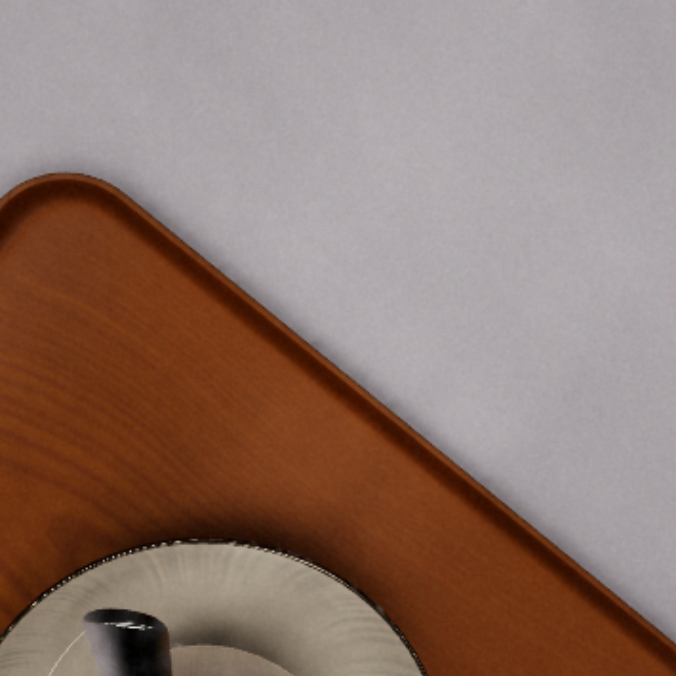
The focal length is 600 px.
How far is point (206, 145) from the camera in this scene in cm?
22.5

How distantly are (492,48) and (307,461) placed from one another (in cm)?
17.1

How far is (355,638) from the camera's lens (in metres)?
0.235

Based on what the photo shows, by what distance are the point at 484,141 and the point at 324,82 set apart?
6.5 cm

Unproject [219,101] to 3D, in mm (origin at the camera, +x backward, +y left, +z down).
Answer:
(-225, 47, -89)

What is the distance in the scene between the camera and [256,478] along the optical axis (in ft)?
0.772

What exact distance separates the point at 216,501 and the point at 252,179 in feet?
0.414

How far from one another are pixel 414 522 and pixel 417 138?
15.0cm

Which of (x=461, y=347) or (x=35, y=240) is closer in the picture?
(x=35, y=240)

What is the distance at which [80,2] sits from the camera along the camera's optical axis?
0.211 metres

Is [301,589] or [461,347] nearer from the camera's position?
[301,589]

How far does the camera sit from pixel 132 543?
0.225 m

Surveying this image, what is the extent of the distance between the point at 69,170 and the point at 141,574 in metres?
0.156

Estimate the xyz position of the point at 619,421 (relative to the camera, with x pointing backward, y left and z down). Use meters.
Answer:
(-0.272, -0.106, 0.034)

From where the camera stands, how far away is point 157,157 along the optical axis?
22.1 cm

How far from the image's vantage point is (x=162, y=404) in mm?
225

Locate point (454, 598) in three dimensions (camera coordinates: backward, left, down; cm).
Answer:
(-25.8, -4.3, 10.7)

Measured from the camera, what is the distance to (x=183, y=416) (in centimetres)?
22.7

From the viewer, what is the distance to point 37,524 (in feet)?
0.705

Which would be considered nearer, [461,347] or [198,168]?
[198,168]
